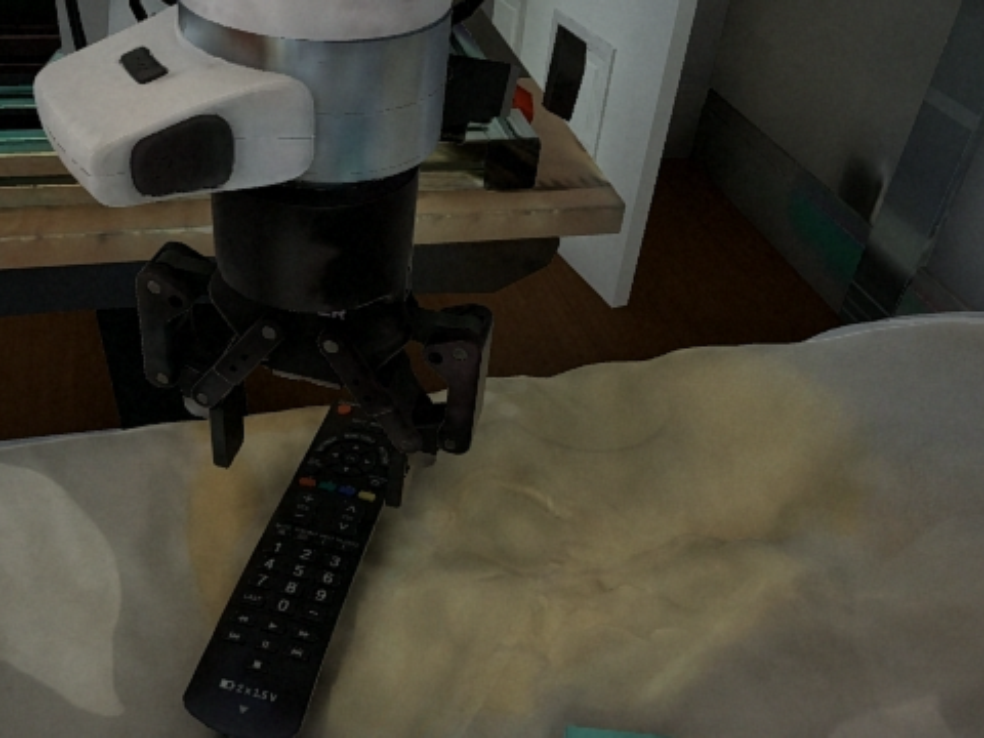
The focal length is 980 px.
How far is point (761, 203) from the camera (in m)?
2.138
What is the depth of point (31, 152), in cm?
65.4
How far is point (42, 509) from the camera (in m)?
0.501
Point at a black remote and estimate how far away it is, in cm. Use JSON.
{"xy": [343, 464], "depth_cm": 51.5}
